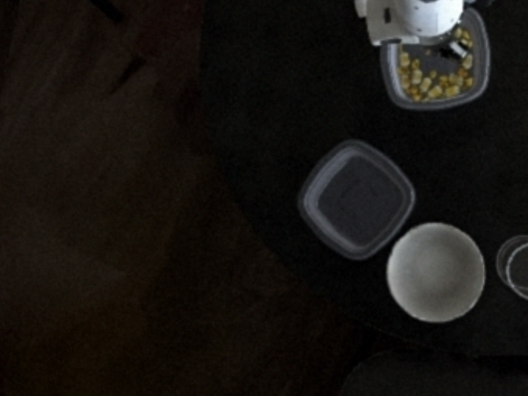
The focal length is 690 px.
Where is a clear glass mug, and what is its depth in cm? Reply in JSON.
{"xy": [520, 265], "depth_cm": 116.4}
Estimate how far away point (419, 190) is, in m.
1.212
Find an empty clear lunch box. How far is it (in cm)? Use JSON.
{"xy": [348, 208], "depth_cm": 123.1}
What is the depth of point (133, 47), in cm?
210.4
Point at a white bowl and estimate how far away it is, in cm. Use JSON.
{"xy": [449, 265], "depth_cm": 119.5}
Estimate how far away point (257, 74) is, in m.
1.262
